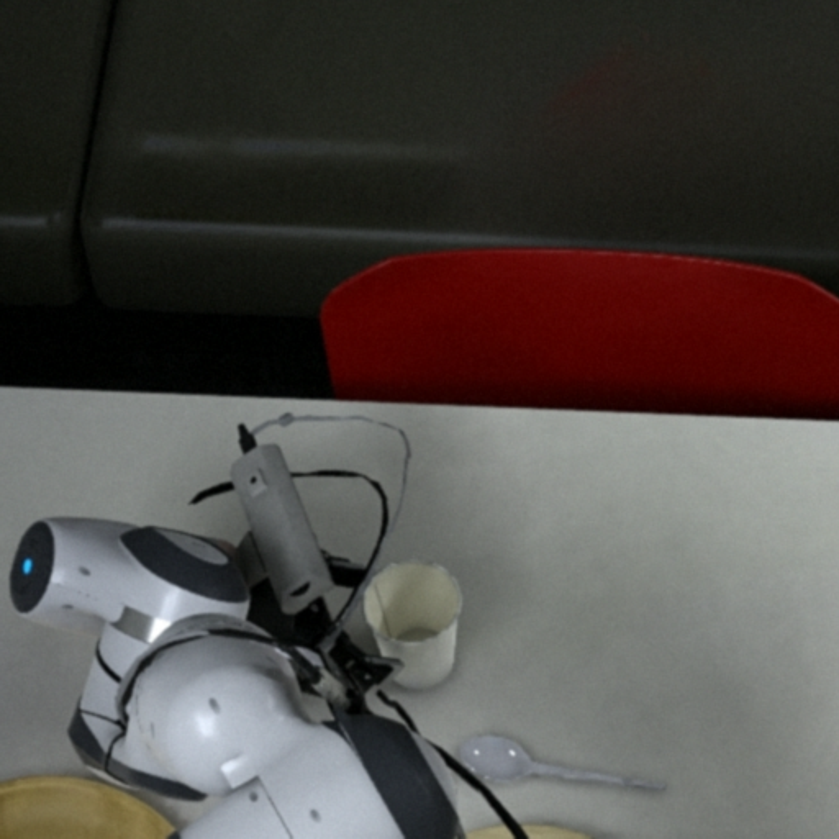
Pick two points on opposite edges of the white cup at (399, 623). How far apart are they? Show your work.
Physical span ≈ 7.0 cm
Opposite edges: (367, 623), (457, 623)
Apparent span = 457 - 367 = 90 px
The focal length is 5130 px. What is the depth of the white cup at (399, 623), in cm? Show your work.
Distance from the camera = focal length × physical span / apparent span = 5130 × 7.0 / 90 = 399.0 cm
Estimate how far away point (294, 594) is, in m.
3.81
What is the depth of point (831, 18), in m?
4.92
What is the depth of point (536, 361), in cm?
432.5
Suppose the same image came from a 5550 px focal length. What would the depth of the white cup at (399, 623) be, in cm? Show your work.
Distance from the camera = focal length × physical span / apparent span = 5550 × 7.0 / 90 = 431.7 cm
